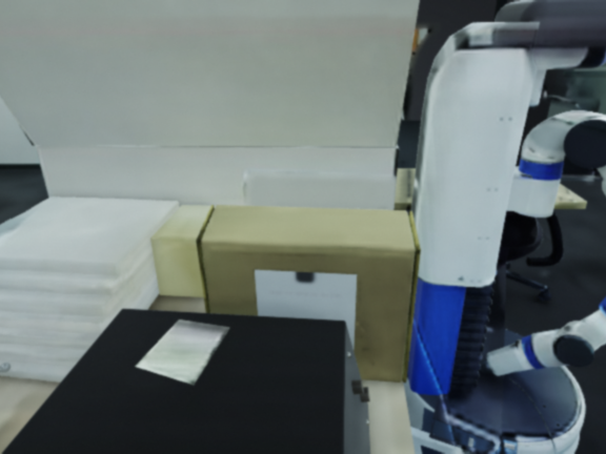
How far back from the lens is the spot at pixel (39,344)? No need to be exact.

approximately 68 cm

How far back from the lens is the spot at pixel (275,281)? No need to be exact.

approximately 61 cm

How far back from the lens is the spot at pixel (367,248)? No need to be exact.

approximately 58 cm

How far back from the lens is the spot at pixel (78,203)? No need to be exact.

approximately 98 cm

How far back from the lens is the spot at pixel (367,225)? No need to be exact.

approximately 61 cm

